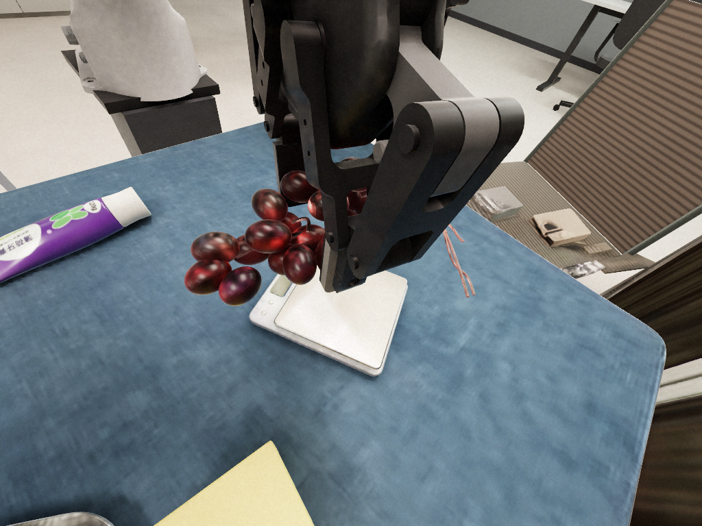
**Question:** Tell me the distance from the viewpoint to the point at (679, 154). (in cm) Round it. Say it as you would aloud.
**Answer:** seventy-three centimetres

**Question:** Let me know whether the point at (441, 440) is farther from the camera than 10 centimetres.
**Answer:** yes

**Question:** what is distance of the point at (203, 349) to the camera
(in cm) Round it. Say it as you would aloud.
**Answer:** twenty-three centimetres

